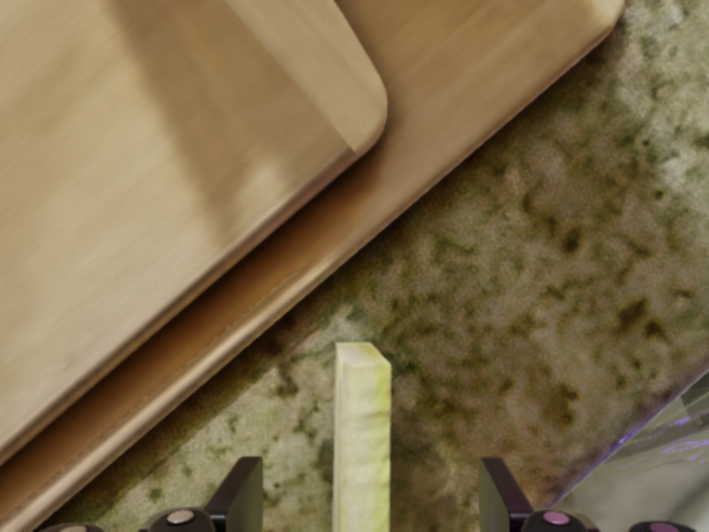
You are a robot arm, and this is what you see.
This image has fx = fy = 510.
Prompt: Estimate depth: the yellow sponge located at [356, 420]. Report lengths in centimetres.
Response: It's roughly 18.4 centimetres from the lens.

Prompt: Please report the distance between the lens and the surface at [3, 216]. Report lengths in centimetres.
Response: The depth is 22.2 centimetres.

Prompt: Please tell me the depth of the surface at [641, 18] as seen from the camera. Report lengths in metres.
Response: It's 0.246 metres away.

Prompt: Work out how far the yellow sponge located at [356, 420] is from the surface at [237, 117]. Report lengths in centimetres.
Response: It's about 13.2 centimetres.

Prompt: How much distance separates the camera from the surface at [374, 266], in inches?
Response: Estimated at 9.8 inches.

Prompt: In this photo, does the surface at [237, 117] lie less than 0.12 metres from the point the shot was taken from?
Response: no

